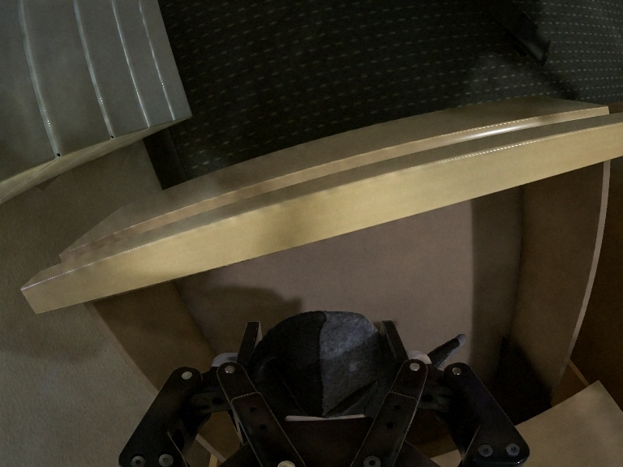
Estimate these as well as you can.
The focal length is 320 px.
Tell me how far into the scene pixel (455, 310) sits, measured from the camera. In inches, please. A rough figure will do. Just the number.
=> 11
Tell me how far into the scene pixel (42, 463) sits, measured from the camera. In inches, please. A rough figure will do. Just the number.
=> 6
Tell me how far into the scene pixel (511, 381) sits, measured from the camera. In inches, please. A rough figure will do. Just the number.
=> 11
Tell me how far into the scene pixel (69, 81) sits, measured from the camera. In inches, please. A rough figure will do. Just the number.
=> 7
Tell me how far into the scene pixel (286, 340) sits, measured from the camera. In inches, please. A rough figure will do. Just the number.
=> 5
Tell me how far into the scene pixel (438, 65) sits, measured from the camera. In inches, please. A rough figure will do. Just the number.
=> 21
